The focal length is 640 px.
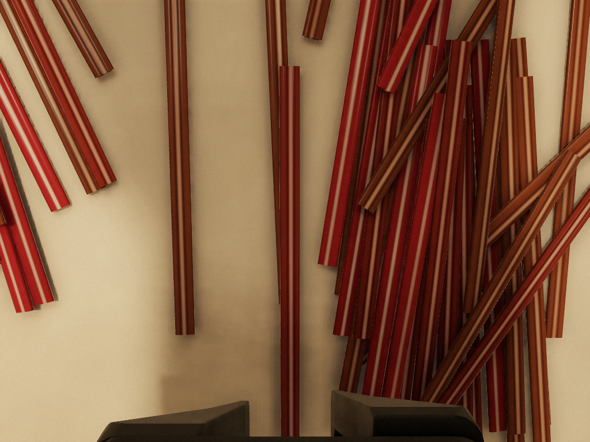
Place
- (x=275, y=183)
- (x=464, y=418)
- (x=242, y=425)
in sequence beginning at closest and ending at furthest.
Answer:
(x=464, y=418), (x=242, y=425), (x=275, y=183)

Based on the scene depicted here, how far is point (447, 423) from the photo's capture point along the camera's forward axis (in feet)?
0.377

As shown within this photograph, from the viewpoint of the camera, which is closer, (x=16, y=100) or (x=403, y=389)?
(x=16, y=100)

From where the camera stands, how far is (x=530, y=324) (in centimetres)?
20.5

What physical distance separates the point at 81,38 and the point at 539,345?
170mm

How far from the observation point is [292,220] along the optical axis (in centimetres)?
19.3

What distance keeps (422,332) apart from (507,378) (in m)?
0.035

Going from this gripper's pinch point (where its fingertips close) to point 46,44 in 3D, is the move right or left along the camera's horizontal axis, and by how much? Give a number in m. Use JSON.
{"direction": "left", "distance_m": 0.069}

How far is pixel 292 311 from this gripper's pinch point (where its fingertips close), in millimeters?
32

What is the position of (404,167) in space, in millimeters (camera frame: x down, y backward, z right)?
(-16, -192, 33)

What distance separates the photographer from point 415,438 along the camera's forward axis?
11.3cm

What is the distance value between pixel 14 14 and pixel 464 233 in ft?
0.477

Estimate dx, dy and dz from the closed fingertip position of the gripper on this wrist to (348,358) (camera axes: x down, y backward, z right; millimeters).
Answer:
(-16, -9, 18)

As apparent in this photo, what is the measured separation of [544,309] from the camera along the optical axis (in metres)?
0.205

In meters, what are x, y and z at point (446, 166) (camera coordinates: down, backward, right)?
(-0.016, -0.187, 0.045)

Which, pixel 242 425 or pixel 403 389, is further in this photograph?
pixel 403 389

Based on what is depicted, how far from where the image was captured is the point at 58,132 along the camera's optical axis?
184mm

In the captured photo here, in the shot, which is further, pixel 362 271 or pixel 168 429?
pixel 362 271

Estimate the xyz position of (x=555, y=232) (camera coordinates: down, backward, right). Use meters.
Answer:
(0.004, -0.203, 0.083)

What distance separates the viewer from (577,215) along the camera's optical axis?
20.1 cm

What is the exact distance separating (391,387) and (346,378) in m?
0.014

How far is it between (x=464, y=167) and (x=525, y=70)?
0.036 meters

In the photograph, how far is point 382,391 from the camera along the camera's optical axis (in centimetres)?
20.1

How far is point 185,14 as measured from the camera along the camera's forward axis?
7.20 inches

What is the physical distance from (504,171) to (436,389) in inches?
2.81

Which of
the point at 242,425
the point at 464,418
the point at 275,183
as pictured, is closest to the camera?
the point at 464,418
